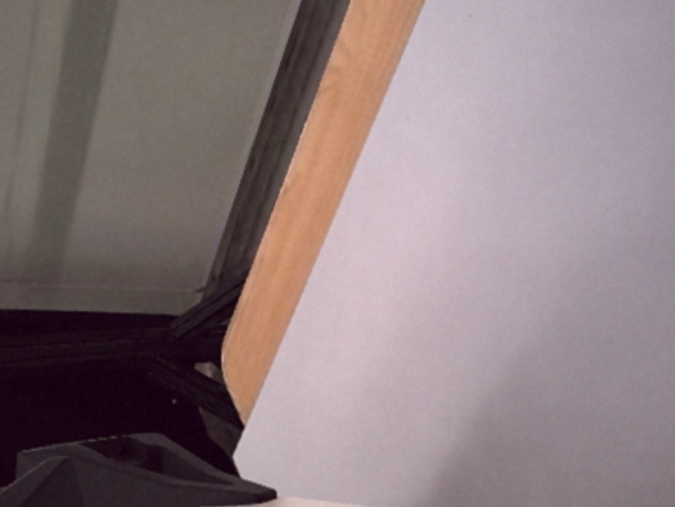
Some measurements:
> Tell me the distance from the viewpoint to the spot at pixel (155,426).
1.892 m
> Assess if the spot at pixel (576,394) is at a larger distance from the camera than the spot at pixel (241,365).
No
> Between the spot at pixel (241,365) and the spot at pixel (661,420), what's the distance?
0.417 m
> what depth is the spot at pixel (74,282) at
1.850 m
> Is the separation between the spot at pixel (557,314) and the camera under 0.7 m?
Yes
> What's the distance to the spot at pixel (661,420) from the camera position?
0.348 m
